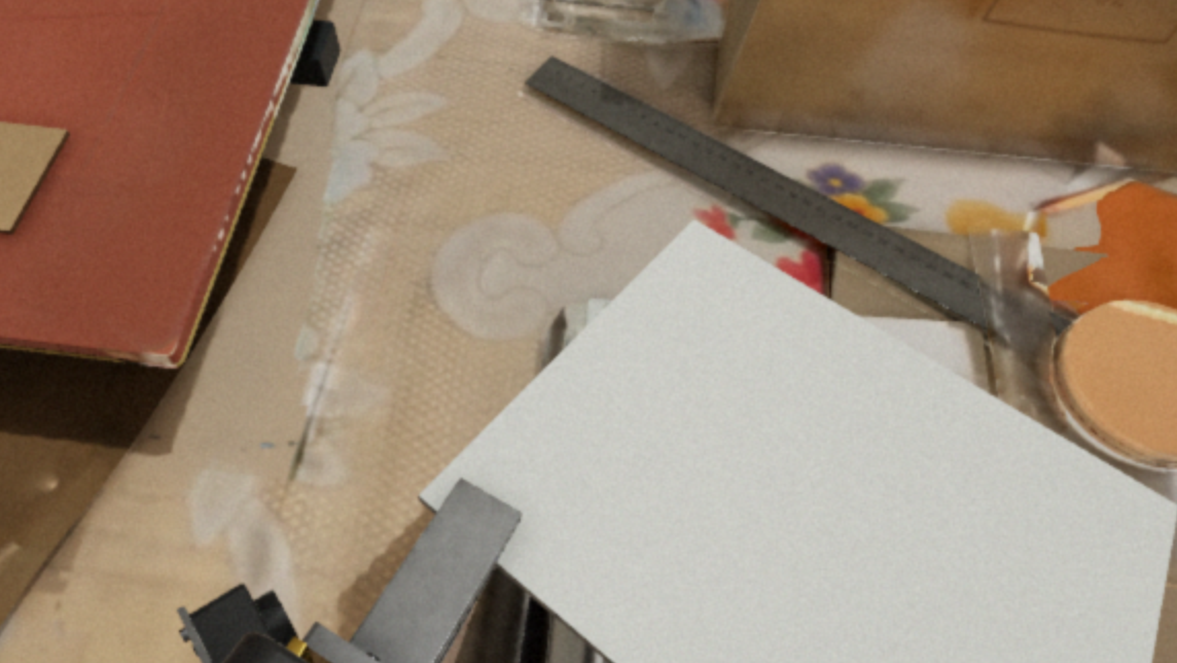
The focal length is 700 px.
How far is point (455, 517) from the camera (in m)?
0.222
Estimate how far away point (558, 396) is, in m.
0.263
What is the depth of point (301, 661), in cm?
13.5
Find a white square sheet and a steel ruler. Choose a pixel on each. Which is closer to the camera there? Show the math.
White square sheet: pixel (986, 579), depth ~ 23.9 cm
Steel ruler: pixel (645, 118), depth ~ 47.5 cm
Comparison: 23.9 < 47.5
Closer to the camera: white square sheet
